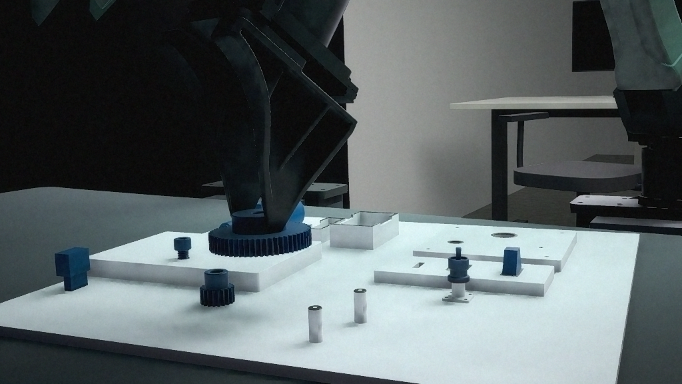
(1) I want to know how far the blue upright block located at (x=513, y=262) is from the camera.
Solution: ~0.503 m
(2) Q: distance between the large blue gear located at (x=240, y=243) and the dark blue flanged cylinder located at (x=458, y=272)?
Solution: ~0.141 m
(3) Compare the depth of the blue t-shaped block located at (x=69, y=259) and the large blue gear located at (x=240, y=243). Which is farther?
Solution: the blue t-shaped block
(4) What's the depth of the small blue gear located at (x=214, y=285) in this frame?
Solution: ~0.479 m
